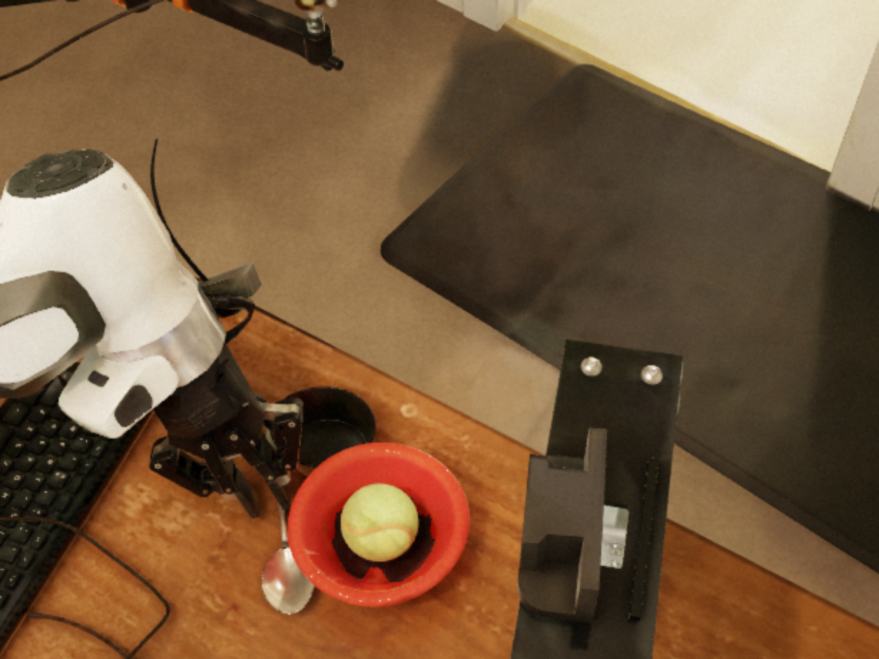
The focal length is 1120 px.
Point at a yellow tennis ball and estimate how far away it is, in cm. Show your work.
Pixel: (390, 522)
Endpoints: (341, 522), (418, 522)
Span in the image = 418 - 341 = 77 px
Real span ~ 6.3 cm
Depth = focal length * real span / span in the image = 1120 * 6.3 / 77 = 91.6 cm
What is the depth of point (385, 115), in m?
2.38
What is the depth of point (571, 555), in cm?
63.9
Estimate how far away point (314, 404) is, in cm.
102.4
